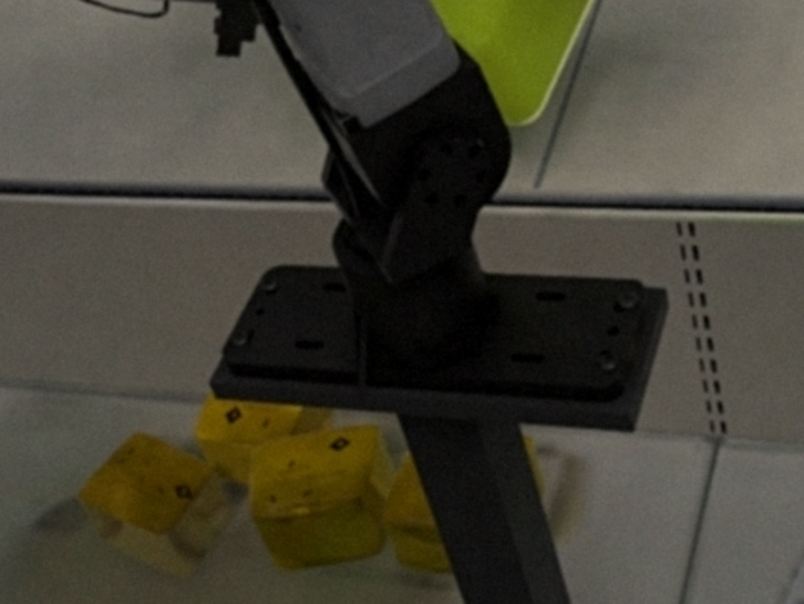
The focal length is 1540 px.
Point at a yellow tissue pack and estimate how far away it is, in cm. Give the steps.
Position in the image: (308, 518)
Edge pixels: (313, 432), (334, 563)
Span in pixels = √((334 − 313)² + (563 − 432)²) = 133 px
Real span ≈ 11.2 cm
Depth = focal length × real span / span in pixels = 1540 × 11.2 / 133 = 129.7 cm
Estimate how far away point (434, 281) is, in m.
0.67
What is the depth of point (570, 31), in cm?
78.3
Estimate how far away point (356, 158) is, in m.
0.62
